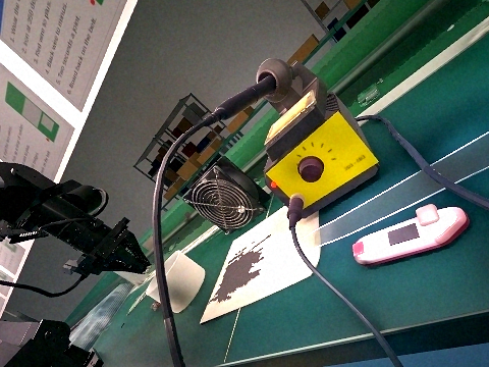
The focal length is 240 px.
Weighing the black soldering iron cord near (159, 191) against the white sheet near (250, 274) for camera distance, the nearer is the black soldering iron cord.
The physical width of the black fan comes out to 126 mm.
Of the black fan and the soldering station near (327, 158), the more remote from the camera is the black fan.
